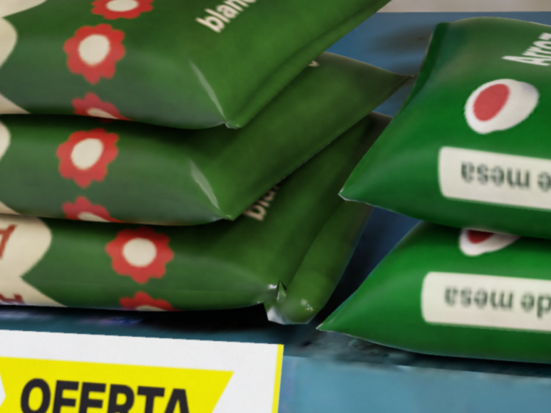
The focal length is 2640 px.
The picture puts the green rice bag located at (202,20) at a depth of 38.9 inches.
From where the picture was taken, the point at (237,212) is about 38.0 inches away.
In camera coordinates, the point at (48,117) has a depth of 40.1 inches.
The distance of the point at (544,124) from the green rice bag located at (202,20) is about 6.1 inches.
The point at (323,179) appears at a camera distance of 40.3 inches.
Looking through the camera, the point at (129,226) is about 39.7 inches away.
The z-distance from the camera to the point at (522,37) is 39.1 inches.
